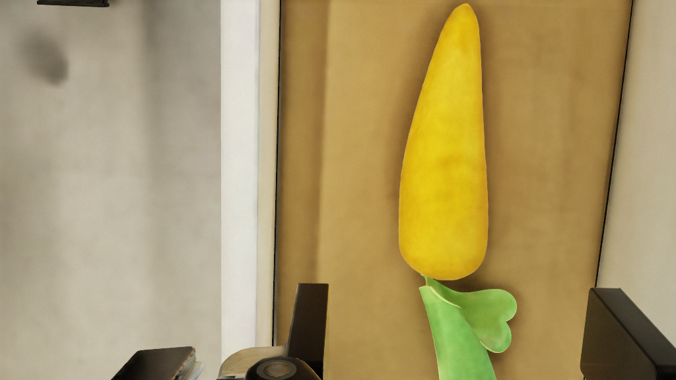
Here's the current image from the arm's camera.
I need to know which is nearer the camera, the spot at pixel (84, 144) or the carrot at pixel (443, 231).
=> carrot at pixel (443, 231)
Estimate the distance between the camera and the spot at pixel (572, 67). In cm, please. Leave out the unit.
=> 30.4
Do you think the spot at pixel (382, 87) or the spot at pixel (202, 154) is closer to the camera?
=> spot at pixel (382, 87)
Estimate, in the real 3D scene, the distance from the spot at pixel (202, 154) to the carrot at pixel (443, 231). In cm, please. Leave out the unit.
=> 57.0
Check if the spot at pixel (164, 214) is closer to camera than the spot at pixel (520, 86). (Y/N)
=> N
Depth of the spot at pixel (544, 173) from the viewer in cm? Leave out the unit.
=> 31.3
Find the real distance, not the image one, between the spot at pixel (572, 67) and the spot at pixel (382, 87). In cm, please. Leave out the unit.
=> 8.3
